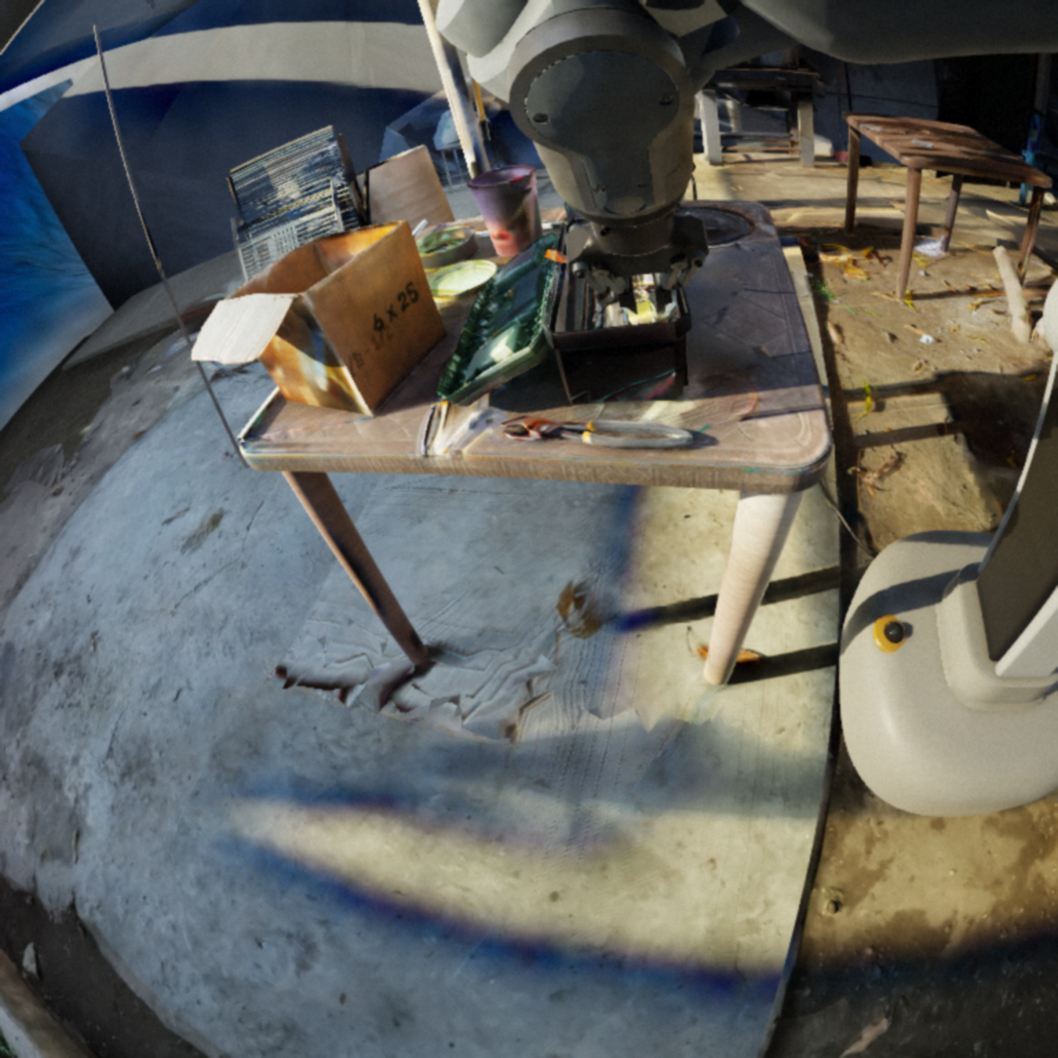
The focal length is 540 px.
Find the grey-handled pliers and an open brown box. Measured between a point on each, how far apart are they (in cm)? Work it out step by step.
Grey-handled pliers: pixel (550, 429), depth ~ 54.4 cm
Open brown box: pixel (323, 327), depth ~ 54.3 cm
Offset across the image ~ 27.9 cm
Depth offset = 54.4 - 54.3 = 0.1 cm
Total distance = sqrt(offset across the image**2 + depth offset**2) = sqrt(27.9**2 + 0.1**2) = 27.9 cm
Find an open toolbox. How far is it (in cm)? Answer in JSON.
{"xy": [597, 360], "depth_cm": 51.9}
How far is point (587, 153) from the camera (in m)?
0.153
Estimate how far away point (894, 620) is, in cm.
78.0
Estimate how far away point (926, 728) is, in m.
0.658
